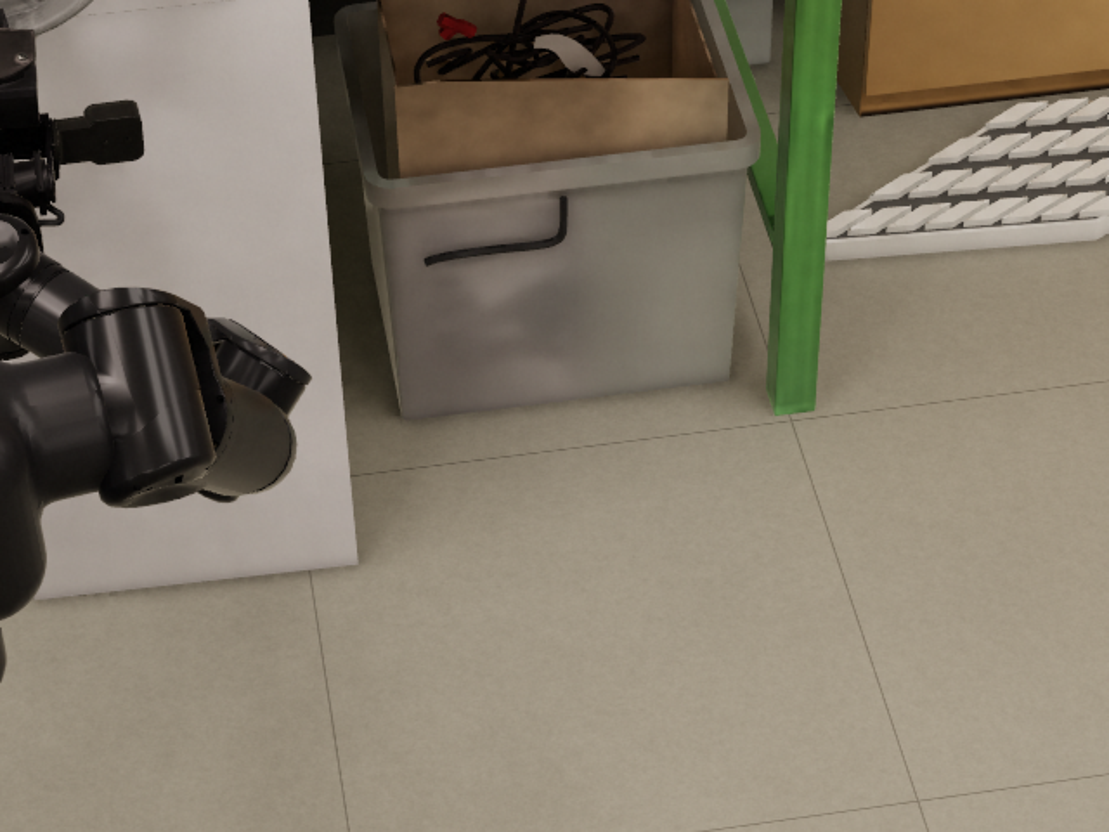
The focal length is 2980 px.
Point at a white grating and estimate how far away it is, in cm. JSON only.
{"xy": [1050, 195], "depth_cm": 385.7}
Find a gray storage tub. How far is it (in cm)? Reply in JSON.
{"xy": [617, 311], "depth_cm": 353.2}
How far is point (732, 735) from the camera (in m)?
3.230
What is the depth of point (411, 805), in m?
3.165
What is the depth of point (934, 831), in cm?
313.0
